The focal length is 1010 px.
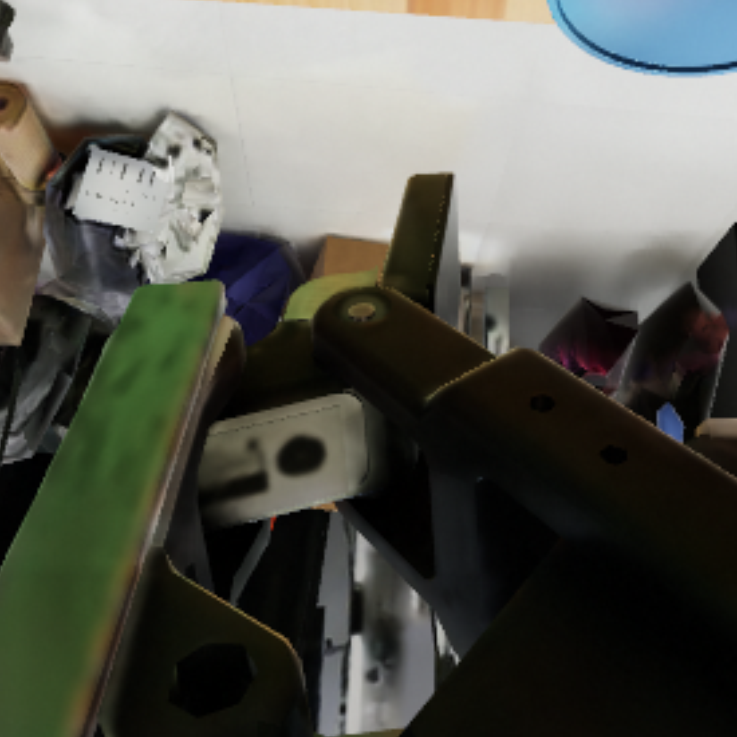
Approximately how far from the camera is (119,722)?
0.074m

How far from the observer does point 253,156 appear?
156.6 centimetres

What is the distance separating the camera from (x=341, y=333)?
0.111 meters

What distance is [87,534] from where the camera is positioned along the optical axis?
84 millimetres

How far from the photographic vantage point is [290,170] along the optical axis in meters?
1.599

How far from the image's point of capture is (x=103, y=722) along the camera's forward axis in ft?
0.244

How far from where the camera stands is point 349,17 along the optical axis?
1201 millimetres

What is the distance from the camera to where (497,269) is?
192.3 cm

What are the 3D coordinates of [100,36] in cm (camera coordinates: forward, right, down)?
(128.9, -34.0, -42.8)

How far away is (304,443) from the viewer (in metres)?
0.115

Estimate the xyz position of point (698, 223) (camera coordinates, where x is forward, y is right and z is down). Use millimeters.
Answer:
(1673, 571, -250)

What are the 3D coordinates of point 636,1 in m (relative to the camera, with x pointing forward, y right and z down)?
(0.190, 0.054, -0.074)
